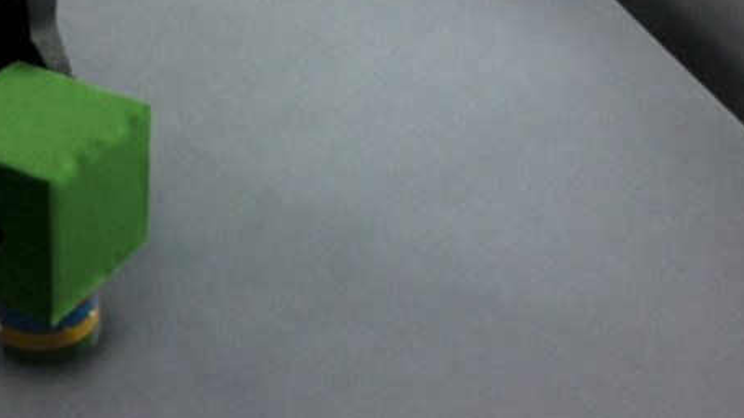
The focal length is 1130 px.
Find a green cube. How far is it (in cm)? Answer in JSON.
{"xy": [77, 161], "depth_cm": 37.0}
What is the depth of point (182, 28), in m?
0.685
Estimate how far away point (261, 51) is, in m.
0.665
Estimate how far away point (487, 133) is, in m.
0.596
